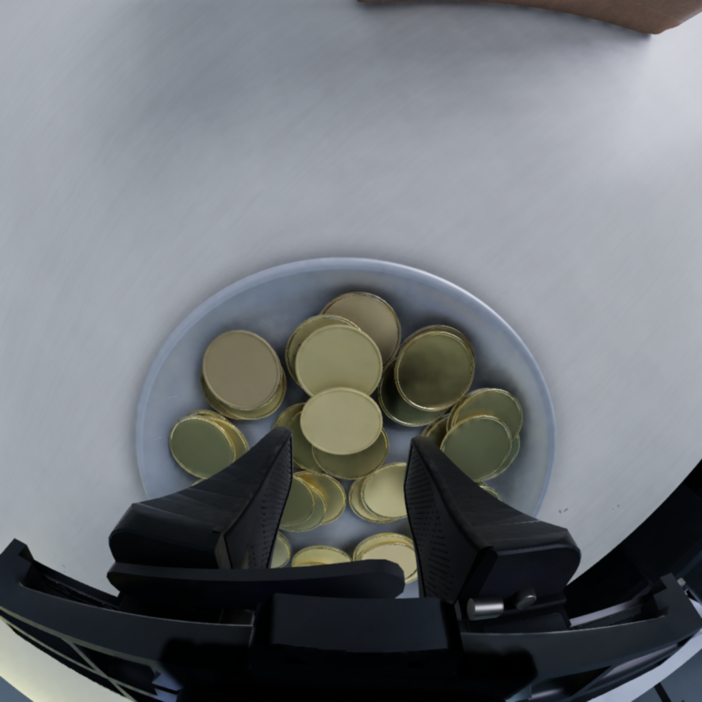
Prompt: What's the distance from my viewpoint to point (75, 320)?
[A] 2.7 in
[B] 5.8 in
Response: [B]

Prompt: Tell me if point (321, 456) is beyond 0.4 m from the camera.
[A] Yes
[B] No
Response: [B]

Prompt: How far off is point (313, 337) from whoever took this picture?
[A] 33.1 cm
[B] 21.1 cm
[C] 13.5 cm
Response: [C]

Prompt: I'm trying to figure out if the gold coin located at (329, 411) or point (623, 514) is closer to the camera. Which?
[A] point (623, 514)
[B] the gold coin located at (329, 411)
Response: [B]

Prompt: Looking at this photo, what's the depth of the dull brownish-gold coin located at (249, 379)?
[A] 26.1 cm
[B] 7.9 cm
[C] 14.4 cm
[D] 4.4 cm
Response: [C]

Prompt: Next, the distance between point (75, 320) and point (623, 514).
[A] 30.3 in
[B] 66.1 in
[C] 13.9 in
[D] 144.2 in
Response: [C]

